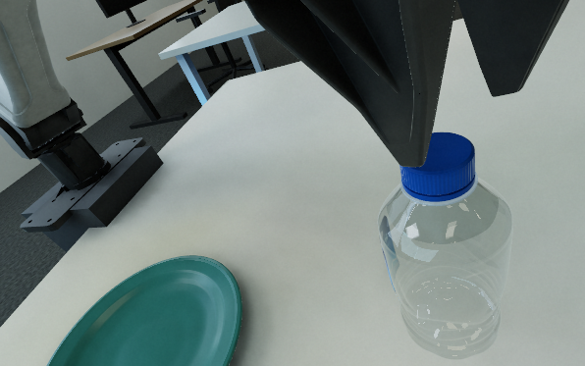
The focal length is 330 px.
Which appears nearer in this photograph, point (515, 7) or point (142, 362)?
point (515, 7)

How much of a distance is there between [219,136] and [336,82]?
47.1cm

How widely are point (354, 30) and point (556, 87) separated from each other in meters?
0.394

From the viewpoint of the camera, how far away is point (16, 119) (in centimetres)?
38.2

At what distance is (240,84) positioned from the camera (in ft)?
2.431

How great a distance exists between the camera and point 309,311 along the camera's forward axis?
0.247m

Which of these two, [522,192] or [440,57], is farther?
[522,192]

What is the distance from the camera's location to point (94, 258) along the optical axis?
403 mm

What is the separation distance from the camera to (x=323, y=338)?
8.95 inches

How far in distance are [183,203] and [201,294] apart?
0.561ft

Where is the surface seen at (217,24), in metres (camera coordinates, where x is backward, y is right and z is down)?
(-1.557, -0.338, -0.720)

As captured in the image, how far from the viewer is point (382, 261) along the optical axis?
10.22 inches

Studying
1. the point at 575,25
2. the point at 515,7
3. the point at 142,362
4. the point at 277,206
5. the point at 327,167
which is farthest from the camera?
the point at 575,25

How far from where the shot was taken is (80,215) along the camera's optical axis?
44.8 centimetres

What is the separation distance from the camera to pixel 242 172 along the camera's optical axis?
1.457 feet

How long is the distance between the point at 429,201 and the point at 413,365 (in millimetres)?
122

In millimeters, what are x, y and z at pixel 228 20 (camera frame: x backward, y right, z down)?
(-1545, -287, -734)
